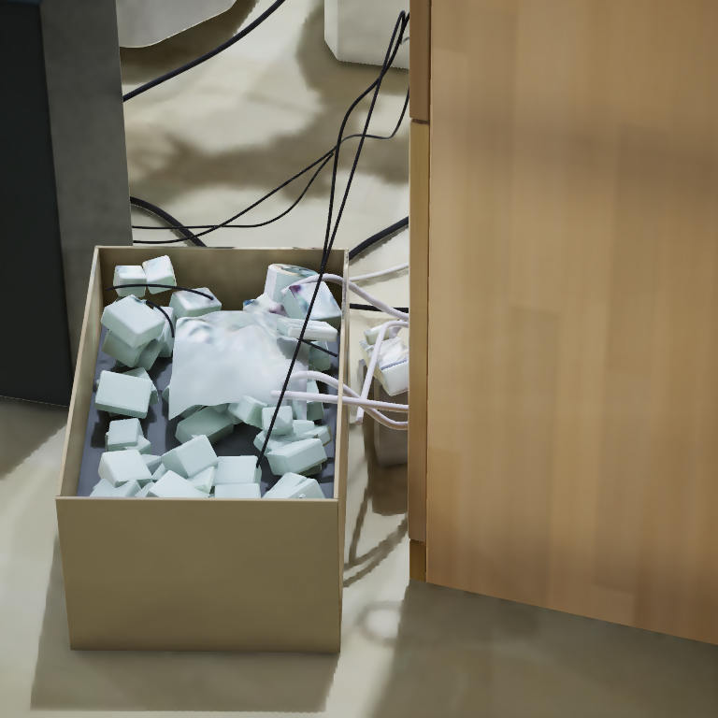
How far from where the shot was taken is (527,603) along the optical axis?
2.585m

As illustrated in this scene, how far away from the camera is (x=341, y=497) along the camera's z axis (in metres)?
2.538

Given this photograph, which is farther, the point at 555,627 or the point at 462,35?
the point at 555,627

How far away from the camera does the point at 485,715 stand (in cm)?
248.0

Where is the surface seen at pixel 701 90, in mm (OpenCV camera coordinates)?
(262, -206, 2194)

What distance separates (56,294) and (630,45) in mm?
735

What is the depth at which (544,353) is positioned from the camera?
7.879ft

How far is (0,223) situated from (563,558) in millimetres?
611

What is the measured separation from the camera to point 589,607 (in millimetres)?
2564

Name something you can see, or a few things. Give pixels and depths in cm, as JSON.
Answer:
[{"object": "wooden cabinet", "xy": [418, 405], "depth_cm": 248.1}, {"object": "light brown wooden panel", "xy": [418, 41], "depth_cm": 224.8}, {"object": "thick black cable", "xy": [371, 241], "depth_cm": 299.6}]

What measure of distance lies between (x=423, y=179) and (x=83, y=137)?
1.567 feet

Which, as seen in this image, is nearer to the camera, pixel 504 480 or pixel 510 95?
pixel 510 95

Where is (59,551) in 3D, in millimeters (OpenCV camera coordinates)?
(-277, 177, 2647)

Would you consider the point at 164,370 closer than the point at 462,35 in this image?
No

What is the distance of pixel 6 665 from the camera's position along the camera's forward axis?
2532 mm

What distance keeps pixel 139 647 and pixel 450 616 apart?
0.279m

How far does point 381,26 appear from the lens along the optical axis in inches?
127.32

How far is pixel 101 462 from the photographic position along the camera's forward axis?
2.510 meters
